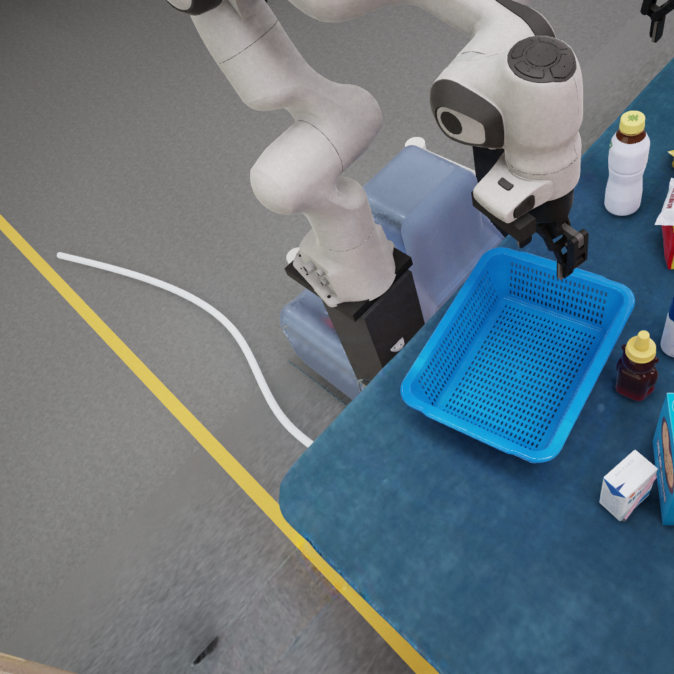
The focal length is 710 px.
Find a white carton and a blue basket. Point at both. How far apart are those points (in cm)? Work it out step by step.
White carton: pixel (617, 484), depth ≈ 98.5 cm
Blue basket: pixel (500, 265), depth ≈ 126.4 cm
Difference in the image plane ≈ 34.8 cm
Depth difference = 126.4 − 98.5 = 27.9 cm
Distance = √(difference in the image plane² + depth difference²) = √(34.8² + 27.9²) = 44.6 cm
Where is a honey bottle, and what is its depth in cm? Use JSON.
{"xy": [644, 381], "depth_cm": 108.8}
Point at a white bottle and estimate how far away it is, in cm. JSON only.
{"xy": [630, 151], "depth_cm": 121.9}
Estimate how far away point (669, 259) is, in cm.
124.6
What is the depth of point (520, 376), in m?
1.223
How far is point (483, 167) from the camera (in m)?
1.625
